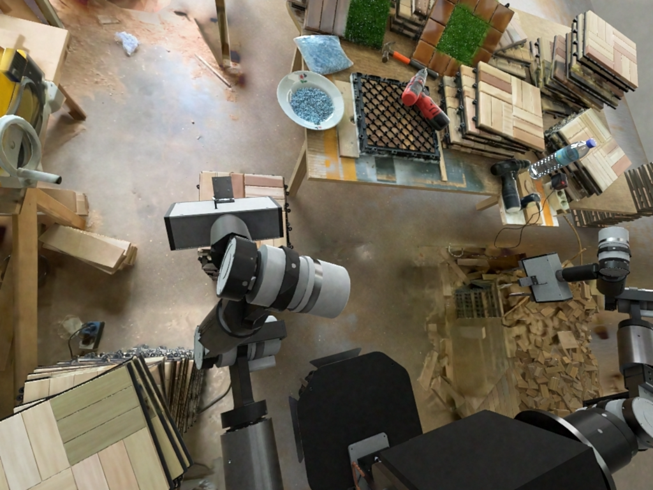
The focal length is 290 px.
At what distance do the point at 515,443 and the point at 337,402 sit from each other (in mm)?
712

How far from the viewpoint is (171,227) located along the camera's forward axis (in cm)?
34.3

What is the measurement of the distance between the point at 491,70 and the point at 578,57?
0.478 metres

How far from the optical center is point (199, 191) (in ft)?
3.232

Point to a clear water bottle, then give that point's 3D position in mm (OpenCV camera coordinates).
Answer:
[537, 170], at (830, -292, 1125)

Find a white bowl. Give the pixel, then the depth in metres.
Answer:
[303,76], 0.915 metres

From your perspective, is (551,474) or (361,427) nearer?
(551,474)

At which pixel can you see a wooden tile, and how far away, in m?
(514, 117), 1.033 m

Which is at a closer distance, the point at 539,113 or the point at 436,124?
the point at 436,124

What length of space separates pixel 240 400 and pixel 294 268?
36.0 centimetres

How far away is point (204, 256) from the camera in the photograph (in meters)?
1.018

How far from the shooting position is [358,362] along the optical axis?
1237 millimetres

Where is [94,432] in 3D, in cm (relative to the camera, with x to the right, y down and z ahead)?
(-49.2, 39.7, 60.7)

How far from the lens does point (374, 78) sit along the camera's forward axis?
1007 mm

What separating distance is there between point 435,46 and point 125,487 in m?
1.594

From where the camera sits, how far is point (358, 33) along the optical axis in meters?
1.028

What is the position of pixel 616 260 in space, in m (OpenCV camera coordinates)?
(0.715, 0.038, 0.704)

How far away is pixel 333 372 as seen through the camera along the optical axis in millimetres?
1197

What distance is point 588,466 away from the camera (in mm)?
526

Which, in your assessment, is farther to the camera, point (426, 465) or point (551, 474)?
point (426, 465)
